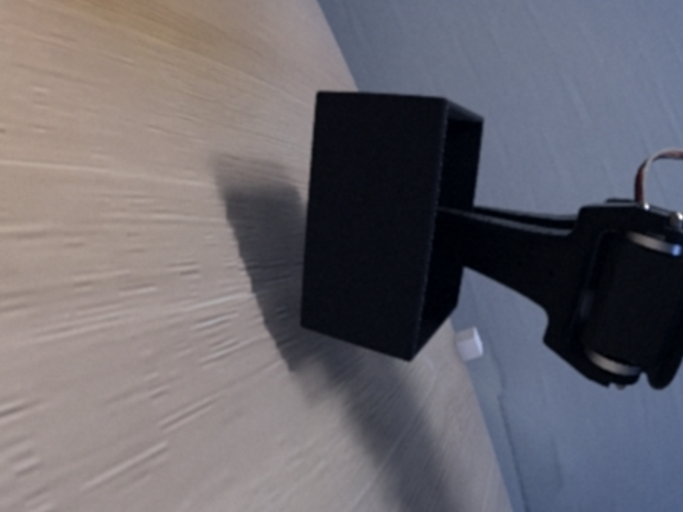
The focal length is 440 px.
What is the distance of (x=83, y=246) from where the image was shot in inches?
3.52

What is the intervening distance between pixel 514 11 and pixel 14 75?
0.457 metres

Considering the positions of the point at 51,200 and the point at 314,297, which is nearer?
the point at 51,200

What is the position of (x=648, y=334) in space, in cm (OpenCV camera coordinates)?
(7.9, 2.0, 9.3)

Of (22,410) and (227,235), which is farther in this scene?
(227,235)

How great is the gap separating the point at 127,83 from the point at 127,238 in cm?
5.4

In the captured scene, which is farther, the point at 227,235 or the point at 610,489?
the point at 610,489

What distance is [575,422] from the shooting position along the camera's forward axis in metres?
0.389

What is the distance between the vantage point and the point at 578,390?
0.388 m

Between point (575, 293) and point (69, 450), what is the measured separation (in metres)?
0.124

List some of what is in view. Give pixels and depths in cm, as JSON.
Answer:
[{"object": "black box", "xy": [416, 162], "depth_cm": 10.5}]

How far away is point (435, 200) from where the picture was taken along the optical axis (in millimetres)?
105

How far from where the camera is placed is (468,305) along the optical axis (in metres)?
0.430

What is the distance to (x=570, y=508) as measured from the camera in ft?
1.277

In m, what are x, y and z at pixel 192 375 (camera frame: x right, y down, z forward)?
(-0.038, 0.031, 0.106)

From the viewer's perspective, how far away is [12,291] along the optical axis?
7.0cm

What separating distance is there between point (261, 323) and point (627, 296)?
0.357 ft

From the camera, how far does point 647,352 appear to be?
9.4 centimetres
